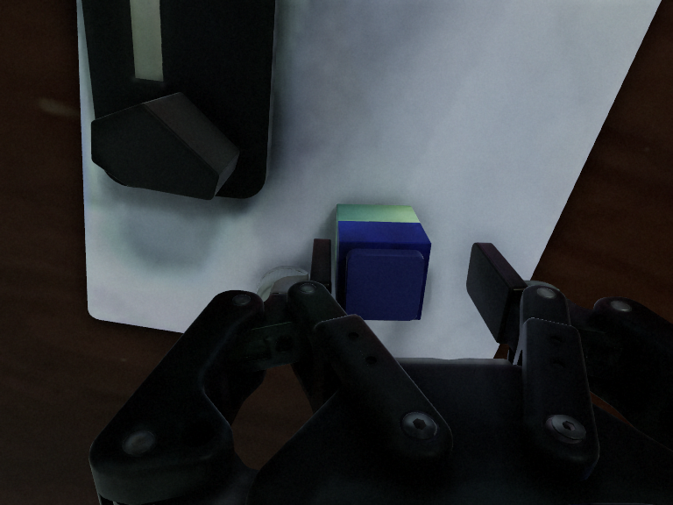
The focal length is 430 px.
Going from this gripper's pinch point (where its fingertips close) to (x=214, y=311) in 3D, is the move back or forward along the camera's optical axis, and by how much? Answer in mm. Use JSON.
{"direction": "back", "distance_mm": 63}

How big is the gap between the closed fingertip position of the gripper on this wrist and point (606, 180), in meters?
0.100

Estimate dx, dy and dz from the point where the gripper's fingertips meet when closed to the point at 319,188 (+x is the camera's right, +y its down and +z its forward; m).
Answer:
(-0.032, -0.029, 0.004)

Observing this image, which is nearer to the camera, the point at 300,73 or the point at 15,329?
the point at 300,73

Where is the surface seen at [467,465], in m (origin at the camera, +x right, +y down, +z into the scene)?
(0.023, 0.037, 0.074)

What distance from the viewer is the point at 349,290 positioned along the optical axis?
14.8 cm

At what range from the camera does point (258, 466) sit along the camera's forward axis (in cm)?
26.0

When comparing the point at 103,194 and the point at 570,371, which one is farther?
the point at 103,194

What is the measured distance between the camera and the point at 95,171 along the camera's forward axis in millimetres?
172

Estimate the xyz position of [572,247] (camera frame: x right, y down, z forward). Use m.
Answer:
(0.111, -0.002, 0.200)

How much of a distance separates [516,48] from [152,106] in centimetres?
12.7

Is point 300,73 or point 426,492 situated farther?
point 300,73

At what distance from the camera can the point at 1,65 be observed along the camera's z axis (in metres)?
0.161

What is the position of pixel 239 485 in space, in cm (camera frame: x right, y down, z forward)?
(-1.7, 4.2, 7.6)

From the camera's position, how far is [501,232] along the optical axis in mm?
188

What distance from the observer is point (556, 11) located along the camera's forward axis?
151 millimetres

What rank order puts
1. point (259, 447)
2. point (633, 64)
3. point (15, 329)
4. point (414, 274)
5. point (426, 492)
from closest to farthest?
point (426, 492)
point (414, 274)
point (633, 64)
point (15, 329)
point (259, 447)

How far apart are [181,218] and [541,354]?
146 mm

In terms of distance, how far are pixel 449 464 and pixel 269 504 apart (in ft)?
0.102

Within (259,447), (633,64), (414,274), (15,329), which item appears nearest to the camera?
(414,274)

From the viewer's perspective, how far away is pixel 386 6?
14.9cm

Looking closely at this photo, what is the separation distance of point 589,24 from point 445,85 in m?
0.054

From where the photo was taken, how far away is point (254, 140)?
0.154 metres

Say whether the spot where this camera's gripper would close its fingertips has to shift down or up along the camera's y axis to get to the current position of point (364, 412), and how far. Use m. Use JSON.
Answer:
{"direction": "down", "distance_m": 0.028}

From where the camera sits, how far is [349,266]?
5.66 inches

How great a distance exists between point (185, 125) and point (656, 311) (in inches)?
9.32

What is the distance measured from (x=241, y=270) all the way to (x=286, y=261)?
0.070ft
